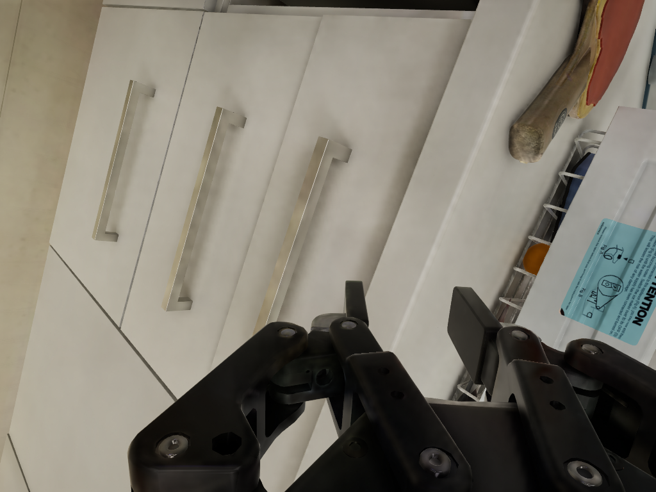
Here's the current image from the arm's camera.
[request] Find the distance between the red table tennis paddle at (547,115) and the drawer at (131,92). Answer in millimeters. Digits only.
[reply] 523
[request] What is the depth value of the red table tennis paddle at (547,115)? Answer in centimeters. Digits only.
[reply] 27.2
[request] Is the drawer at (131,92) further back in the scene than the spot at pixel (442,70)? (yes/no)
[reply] yes
